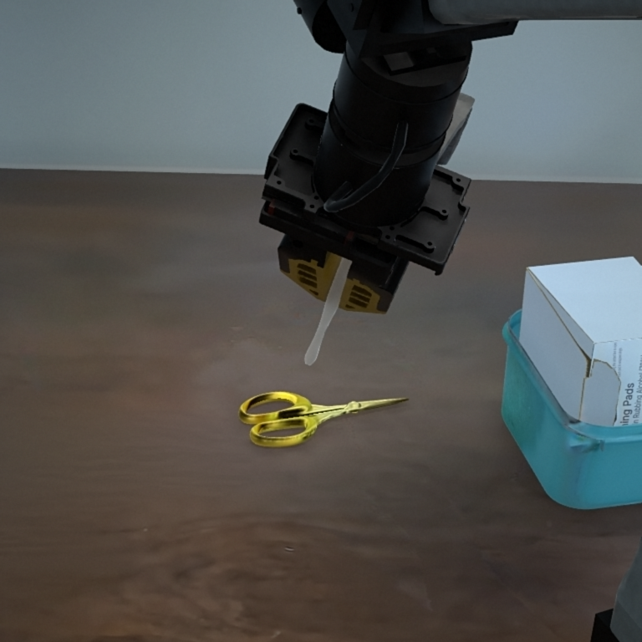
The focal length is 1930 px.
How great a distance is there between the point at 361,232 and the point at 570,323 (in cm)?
18.3

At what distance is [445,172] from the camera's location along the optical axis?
3.178 feet

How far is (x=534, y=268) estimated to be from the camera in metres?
1.11

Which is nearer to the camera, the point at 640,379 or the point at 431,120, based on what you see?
the point at 431,120

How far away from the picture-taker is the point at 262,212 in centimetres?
95.1

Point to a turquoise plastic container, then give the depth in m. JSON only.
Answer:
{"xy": [574, 477], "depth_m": 1.070}

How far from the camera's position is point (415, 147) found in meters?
0.90

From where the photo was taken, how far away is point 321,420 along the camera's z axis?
1.15 metres

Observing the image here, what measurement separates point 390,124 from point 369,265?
0.310ft

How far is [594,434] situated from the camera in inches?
41.11

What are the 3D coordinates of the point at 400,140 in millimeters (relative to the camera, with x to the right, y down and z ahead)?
(36, -81, 871)

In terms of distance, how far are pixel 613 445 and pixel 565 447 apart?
0.03m

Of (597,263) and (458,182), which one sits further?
(597,263)

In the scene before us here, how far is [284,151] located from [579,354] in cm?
20.8

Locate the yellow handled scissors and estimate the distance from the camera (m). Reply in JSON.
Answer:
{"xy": [302, 412], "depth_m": 1.154}

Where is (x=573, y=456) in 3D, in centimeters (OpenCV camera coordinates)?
(13.9, 7.4, 106.2)

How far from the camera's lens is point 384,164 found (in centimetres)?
87.2

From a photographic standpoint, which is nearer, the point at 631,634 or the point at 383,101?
the point at 631,634

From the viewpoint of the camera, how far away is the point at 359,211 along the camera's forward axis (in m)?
0.93
